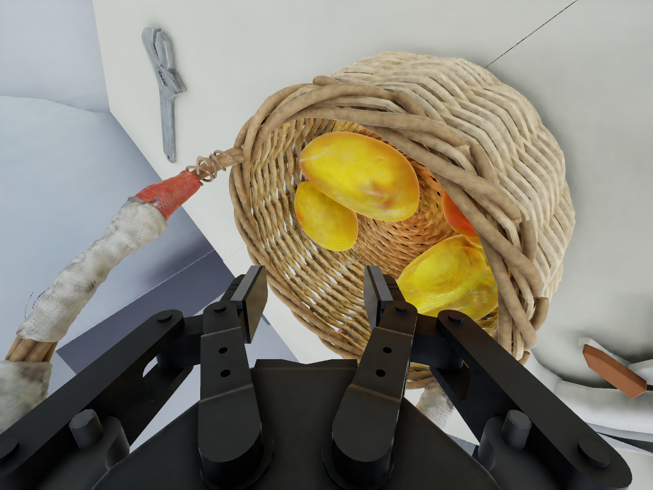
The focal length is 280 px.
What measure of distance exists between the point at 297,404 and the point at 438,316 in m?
0.06

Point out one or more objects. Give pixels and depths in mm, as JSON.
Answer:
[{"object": "silver adjustable wrench", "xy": [152, 37], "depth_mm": 334}, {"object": "mango", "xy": [375, 175], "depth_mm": 180}]

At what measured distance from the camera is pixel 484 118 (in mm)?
116

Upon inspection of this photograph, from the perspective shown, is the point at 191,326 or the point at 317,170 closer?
the point at 191,326

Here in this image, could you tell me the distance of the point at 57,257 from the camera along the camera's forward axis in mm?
519

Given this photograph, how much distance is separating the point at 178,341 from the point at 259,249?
0.13 meters

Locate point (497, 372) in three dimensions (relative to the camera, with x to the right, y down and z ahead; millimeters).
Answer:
(48, 36, 80)

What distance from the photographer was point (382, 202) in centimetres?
18.2

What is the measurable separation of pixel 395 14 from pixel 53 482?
242 millimetres

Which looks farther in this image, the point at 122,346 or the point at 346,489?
the point at 122,346

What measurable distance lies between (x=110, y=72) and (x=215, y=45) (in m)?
0.36

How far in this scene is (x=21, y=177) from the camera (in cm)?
50.7

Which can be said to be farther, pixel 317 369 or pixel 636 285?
pixel 636 285

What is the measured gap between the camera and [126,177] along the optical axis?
23.79 inches

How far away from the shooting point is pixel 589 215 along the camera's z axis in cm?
16.2

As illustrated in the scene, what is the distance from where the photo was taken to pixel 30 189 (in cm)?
51.4

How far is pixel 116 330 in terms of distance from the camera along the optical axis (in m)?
1.26

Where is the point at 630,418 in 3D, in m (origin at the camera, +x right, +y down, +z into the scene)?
(0.199, 0.113, 0.184)
